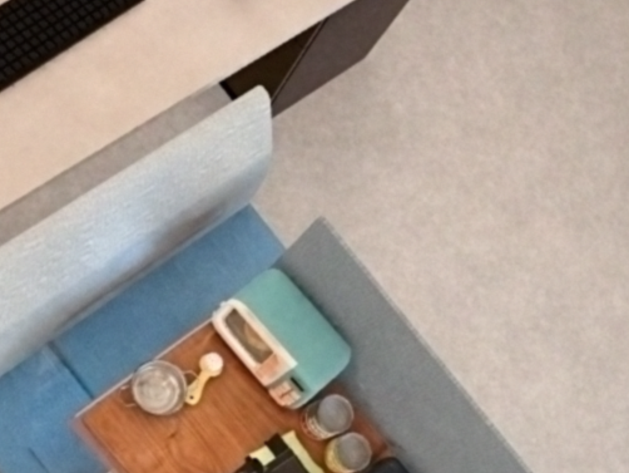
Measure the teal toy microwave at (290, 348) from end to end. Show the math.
Physical span ≈ 21.1 cm
Edges: (240, 291), (323, 386)
Span in pixels = √((323 - 240)² + (386 - 291)²) = 126 px
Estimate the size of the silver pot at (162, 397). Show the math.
Physical span ≈ 10.2 cm
Edges: (139, 410), (177, 366)
Span in pixels = √((177 - 139)² + (410 - 366)²) = 58 px
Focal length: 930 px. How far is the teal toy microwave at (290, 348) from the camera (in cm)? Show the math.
Distance = focal length × physical span / span in pixels = 930 × 21.1 / 126 = 155.7 cm
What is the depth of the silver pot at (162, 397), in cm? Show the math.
Distance = focal length × physical span / span in pixels = 930 × 10.2 / 58 = 163.6 cm
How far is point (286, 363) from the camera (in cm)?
153.4
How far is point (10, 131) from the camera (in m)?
1.64
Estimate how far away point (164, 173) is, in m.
1.59
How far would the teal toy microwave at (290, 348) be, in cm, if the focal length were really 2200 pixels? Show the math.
Distance = focal length × physical span / span in pixels = 2200 × 21.1 / 126 = 368.4 cm
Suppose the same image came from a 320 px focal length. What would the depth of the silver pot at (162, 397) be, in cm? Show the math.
Distance = focal length × physical span / span in pixels = 320 × 10.2 / 58 = 56.3 cm
